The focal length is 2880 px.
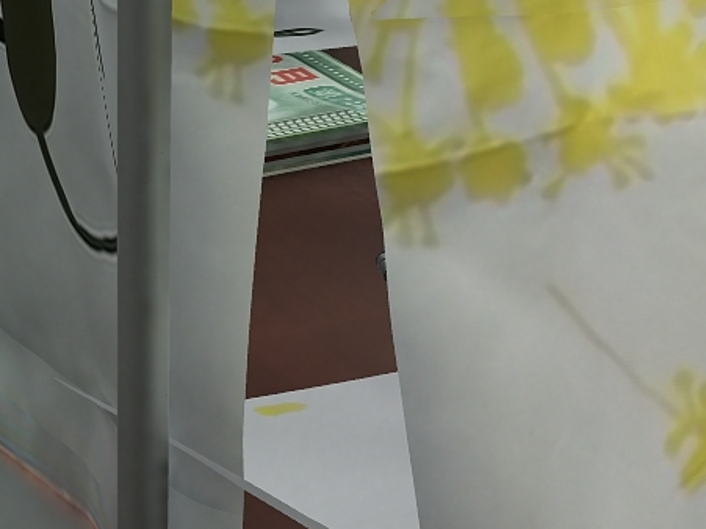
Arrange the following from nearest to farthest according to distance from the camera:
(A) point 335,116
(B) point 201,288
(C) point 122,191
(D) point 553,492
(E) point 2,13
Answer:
(D) point 553,492, (C) point 122,191, (B) point 201,288, (E) point 2,13, (A) point 335,116

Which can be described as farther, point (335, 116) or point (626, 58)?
point (335, 116)

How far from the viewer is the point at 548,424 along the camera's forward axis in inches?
43.06

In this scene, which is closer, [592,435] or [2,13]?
[592,435]

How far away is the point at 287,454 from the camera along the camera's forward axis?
4.483ft

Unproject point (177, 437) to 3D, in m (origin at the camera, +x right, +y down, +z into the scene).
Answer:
(-0.079, 0.078, 1.301)

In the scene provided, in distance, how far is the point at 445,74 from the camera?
1.116 metres

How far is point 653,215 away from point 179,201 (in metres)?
0.243

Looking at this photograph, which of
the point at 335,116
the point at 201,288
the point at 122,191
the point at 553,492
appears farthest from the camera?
the point at 335,116

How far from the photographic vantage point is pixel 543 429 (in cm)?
109.3

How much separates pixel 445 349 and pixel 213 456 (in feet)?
0.703

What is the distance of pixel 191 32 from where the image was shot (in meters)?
1.239

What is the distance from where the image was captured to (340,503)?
1297 mm

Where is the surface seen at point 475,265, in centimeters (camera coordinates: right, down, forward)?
(4.7, 0.0, 110.6)

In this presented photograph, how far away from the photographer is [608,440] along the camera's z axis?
110.0cm

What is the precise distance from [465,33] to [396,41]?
1.07 inches

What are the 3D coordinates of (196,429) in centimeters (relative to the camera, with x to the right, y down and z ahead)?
(-7.0, 7.4, 128.6)

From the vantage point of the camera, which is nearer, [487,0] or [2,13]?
[487,0]

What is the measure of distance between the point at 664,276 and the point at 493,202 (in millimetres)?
73

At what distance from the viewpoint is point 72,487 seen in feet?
4.646

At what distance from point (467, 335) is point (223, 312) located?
187 mm

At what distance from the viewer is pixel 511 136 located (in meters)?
1.108

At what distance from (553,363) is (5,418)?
452 mm
